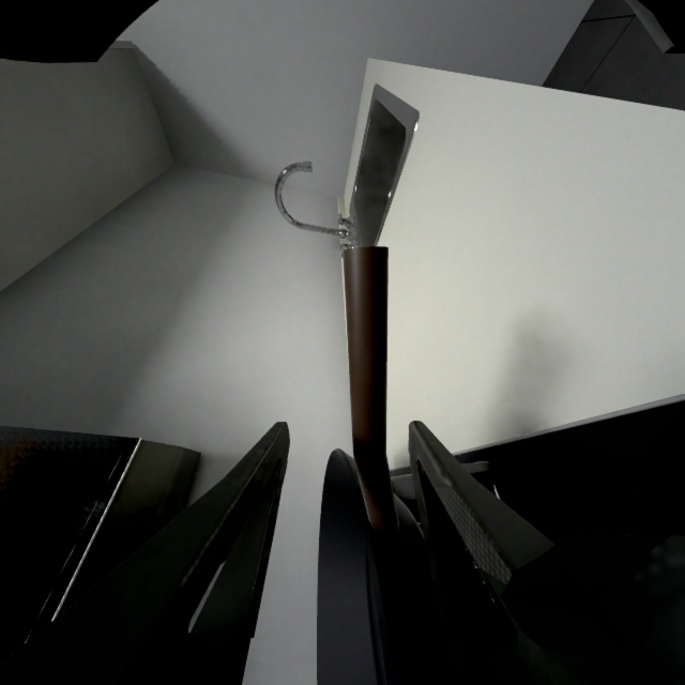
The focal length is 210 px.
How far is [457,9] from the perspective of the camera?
2.627 ft

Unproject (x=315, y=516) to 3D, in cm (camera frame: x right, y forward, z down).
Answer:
(-5.1, 39.4, 32.3)

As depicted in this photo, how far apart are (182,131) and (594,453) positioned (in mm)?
1696

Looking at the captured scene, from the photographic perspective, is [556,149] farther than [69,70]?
No

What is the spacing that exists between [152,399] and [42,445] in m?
0.202

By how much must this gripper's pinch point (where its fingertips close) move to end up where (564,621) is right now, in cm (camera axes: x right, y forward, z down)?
(0.7, -9.0, -2.8)

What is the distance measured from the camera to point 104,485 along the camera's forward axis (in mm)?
274

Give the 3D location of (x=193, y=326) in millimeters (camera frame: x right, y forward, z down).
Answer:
(-407, 577, -42)

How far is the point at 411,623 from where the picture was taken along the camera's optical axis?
10.2 centimetres

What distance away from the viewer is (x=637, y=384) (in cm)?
10.6

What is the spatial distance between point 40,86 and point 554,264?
4.043 feet

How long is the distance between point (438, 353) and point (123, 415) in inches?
23.62

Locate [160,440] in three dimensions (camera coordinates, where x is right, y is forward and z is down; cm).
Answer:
(-35.8, 41.5, 19.2)

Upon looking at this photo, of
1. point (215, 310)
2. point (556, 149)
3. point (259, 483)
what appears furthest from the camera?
point (215, 310)

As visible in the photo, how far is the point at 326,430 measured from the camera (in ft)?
1.595

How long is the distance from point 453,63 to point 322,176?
27.57 inches

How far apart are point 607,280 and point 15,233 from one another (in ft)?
3.651

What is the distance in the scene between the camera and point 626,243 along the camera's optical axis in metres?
0.114

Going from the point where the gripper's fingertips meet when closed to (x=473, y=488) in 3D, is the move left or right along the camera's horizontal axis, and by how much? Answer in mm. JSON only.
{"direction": "right", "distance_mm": 34}

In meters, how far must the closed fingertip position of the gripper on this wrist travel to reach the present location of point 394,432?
0.302

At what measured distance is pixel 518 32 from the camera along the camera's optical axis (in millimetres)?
848

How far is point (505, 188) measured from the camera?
7.46 inches

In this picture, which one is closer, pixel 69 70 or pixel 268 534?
pixel 268 534

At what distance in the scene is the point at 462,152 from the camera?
0.820 ft

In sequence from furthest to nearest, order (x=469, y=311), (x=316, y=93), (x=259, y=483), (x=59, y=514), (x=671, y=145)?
(x=316, y=93), (x=59, y=514), (x=469, y=311), (x=671, y=145), (x=259, y=483)

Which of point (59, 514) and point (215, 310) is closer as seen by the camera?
point (59, 514)

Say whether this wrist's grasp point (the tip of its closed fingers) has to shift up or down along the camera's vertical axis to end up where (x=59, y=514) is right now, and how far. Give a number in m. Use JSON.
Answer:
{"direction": "down", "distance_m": 0.157}
